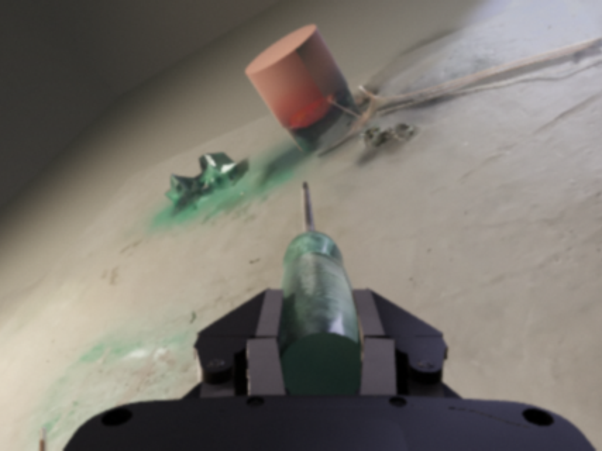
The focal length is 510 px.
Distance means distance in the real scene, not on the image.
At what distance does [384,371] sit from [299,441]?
0.050m

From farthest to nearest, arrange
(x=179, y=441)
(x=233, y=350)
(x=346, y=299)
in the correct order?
(x=346, y=299), (x=233, y=350), (x=179, y=441)

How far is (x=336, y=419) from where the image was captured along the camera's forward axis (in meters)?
0.081

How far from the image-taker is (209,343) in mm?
138

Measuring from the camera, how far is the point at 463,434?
7.7 cm

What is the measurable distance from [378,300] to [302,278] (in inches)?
1.29

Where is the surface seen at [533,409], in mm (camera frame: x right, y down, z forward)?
(39, 31, 84)

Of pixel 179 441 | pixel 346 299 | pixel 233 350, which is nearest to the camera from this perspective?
pixel 179 441

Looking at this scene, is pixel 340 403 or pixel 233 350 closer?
pixel 340 403

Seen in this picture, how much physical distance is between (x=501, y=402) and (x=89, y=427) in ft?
0.221

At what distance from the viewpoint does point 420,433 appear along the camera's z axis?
7.8cm

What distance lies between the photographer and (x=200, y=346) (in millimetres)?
136

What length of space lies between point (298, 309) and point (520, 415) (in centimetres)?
8.6

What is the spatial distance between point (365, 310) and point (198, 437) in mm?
88

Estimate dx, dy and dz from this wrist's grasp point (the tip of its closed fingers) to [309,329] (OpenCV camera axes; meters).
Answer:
(-0.004, -0.005, -0.031)

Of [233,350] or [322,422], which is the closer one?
[322,422]

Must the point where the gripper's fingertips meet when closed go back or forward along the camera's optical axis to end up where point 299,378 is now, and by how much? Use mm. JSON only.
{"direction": "back", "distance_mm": 27}

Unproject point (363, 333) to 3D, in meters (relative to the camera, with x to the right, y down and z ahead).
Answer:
(0.017, 0.030, 0.142)

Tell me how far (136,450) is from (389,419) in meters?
0.039

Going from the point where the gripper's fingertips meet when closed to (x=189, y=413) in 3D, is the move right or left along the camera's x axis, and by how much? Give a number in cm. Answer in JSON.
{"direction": "left", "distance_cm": 2.4}

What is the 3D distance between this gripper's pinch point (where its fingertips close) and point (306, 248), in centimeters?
6.8

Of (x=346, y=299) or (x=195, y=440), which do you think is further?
(x=346, y=299)

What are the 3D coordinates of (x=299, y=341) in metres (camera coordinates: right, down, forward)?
(0.000, 0.033, 0.145)

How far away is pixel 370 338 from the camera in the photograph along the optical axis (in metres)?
0.138

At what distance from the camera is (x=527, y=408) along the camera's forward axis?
8.4 cm

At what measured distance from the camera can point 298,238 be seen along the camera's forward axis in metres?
0.251

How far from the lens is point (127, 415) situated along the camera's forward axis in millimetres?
85
